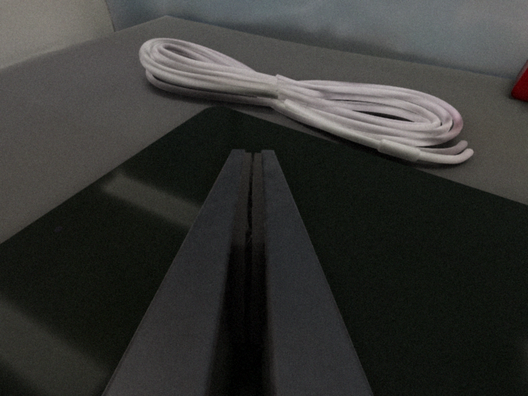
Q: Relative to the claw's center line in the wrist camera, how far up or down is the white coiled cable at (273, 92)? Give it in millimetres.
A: up 24 mm
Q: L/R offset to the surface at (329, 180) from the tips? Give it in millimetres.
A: right 31 mm
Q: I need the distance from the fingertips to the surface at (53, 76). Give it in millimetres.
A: 179 mm
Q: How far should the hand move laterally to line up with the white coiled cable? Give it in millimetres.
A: right 10 mm
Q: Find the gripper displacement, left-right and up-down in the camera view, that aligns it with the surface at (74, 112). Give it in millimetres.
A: left 98 mm; up 14 mm
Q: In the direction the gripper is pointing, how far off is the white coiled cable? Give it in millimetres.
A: 75 mm
